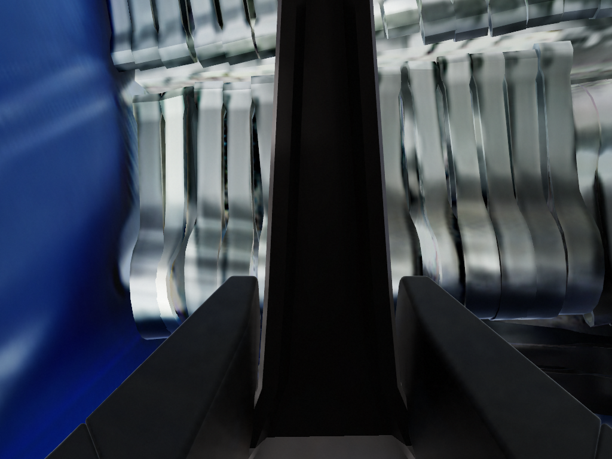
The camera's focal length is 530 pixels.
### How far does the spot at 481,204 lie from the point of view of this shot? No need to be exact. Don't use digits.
Eleven inches

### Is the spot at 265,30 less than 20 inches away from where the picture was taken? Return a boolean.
True

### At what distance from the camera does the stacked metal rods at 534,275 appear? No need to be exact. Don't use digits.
Ten inches

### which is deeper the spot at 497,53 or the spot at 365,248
The spot at 497,53

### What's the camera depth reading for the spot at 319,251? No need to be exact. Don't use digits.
Three inches

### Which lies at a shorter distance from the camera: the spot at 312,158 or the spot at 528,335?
The spot at 312,158

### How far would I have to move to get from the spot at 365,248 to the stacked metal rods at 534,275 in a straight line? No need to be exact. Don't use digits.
Eight inches

